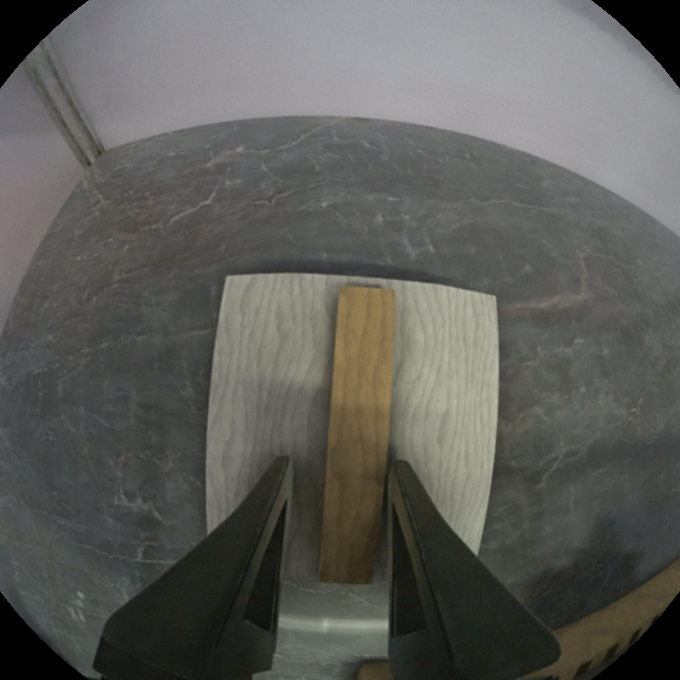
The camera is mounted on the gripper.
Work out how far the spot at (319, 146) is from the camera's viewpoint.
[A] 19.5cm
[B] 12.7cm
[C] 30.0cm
[A]
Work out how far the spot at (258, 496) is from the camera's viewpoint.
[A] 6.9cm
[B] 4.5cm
[A]
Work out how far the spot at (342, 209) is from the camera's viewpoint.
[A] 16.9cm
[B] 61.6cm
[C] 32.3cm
[A]
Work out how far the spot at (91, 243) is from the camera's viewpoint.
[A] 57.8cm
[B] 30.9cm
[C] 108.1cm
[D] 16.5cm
[D]
